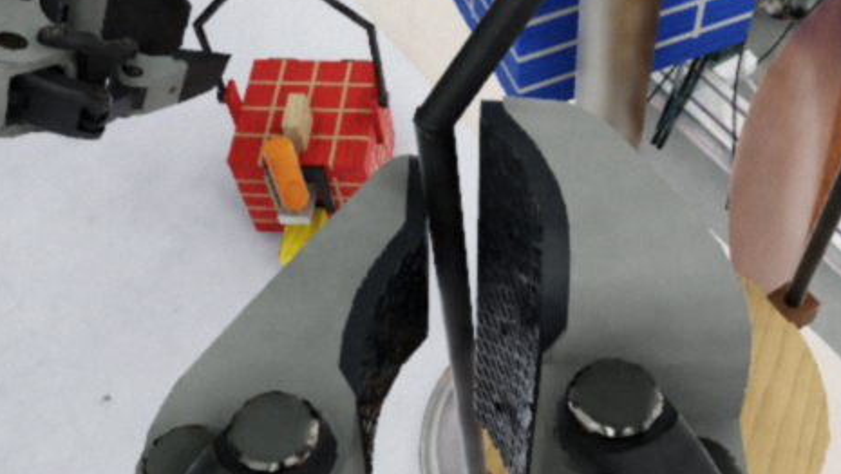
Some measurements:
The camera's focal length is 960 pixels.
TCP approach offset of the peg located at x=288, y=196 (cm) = 22.4
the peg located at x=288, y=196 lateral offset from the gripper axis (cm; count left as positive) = 9.2
